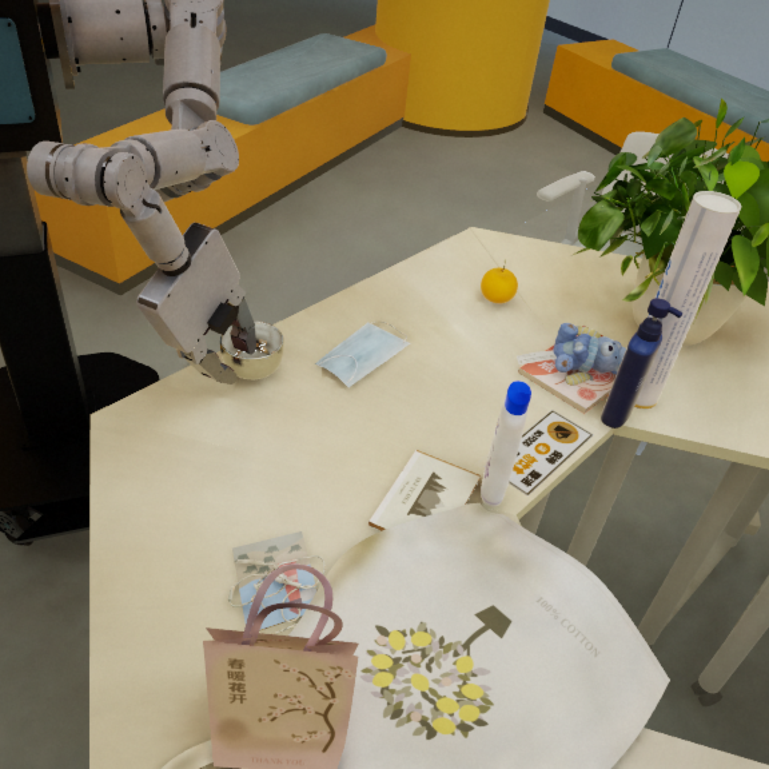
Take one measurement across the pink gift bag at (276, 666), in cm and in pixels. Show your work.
Actual size ≈ 15.0 cm
Edge pixels: (205, 666), (357, 666)
Apparent size = 357 - 205 = 152 px
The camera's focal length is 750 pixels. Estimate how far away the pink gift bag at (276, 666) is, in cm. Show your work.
Distance = focal length · actual size / apparent size = 750 · 15.0 / 152 = 74.0 cm
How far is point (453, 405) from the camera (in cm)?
130.9
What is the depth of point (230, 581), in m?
1.01
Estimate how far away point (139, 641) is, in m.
0.94
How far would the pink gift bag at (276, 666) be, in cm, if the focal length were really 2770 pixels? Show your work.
Distance = focal length · actual size / apparent size = 2770 · 15.0 / 152 = 273.4 cm
